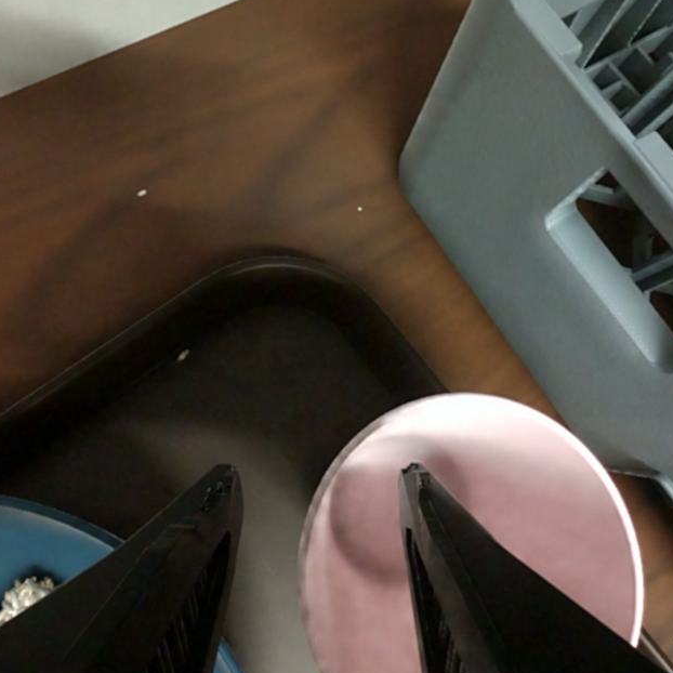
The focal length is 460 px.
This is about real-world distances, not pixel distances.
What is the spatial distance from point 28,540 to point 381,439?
0.128 metres

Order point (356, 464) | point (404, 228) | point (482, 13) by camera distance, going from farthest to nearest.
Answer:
1. point (404, 228)
2. point (356, 464)
3. point (482, 13)

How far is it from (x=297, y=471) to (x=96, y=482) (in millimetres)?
75

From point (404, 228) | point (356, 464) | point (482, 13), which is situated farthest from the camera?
point (404, 228)

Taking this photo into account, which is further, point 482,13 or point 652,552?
point 652,552

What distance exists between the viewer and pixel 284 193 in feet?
0.696

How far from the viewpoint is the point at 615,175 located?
122 millimetres

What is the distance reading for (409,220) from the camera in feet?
0.707

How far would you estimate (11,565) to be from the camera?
0.528ft

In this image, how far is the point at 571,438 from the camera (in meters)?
0.106

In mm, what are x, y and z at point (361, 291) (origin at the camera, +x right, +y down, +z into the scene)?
(10, -18, 185)

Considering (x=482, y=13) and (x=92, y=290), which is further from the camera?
(x=92, y=290)

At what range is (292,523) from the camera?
177mm

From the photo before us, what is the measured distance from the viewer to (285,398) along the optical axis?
0.615 feet

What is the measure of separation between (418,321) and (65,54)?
200 millimetres

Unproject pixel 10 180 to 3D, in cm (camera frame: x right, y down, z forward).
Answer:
(-14.1, -6.8, 20.0)

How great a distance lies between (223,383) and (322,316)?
0.049 meters

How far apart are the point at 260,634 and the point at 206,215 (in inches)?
6.66

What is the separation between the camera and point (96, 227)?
0.655ft

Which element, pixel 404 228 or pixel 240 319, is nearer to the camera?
pixel 240 319

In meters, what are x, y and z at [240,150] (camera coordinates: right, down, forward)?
(-0.045, -0.087, 0.215)

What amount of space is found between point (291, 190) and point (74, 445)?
139 millimetres

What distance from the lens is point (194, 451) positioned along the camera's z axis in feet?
0.589
